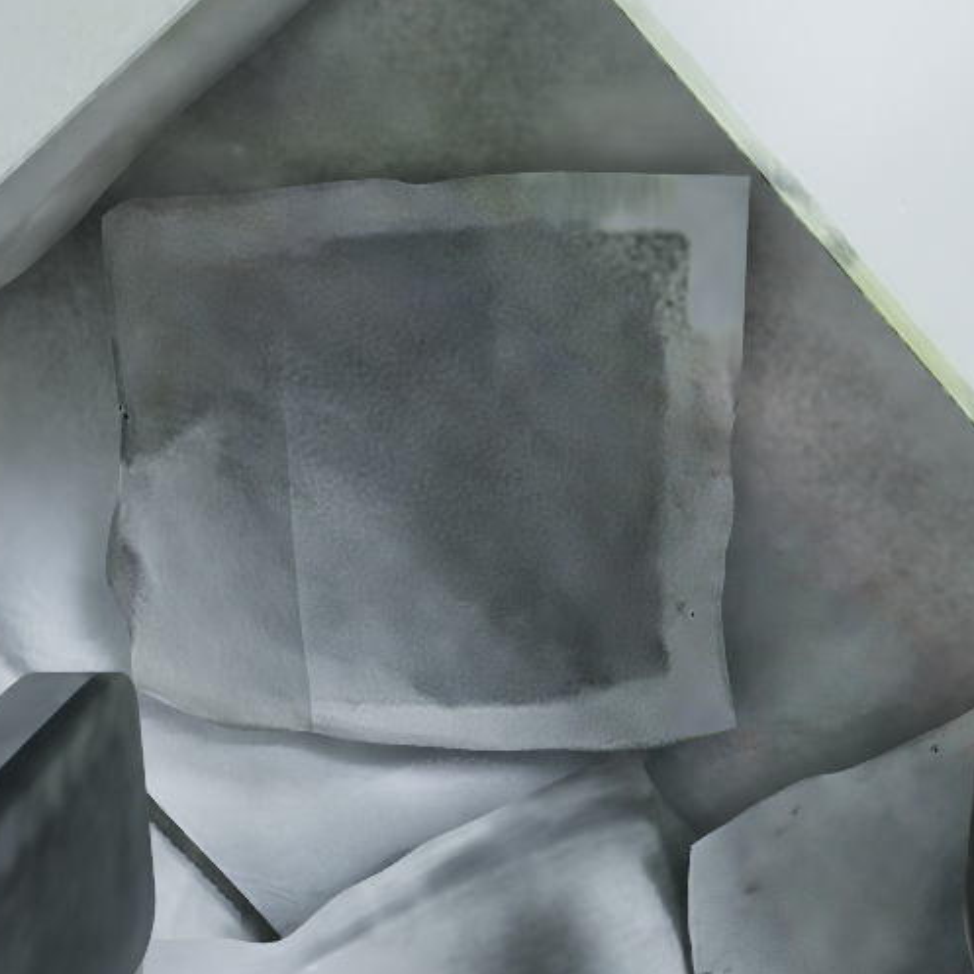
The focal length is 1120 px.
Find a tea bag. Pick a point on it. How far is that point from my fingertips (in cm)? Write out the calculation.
Where the fingertips would meet: pixel (553, 764), depth ≈ 8.5 cm
Tea bag: pixel (453, 518), depth ≈ 12.3 cm
Ahead = object depth - fingertip depth = 12.3 - 8.5 = 3.8 cm
Right of the fingertips ≈ -1.3 cm
Down from the fingertips ≈ -1.4 cm
Total distance = √(ahead² + right² + down²) = √(3.8² + (-1.3)² + (-1.4)²) = 4.3 cm
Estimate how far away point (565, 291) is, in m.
0.121
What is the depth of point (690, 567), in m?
0.128
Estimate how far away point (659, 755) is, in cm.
13.8
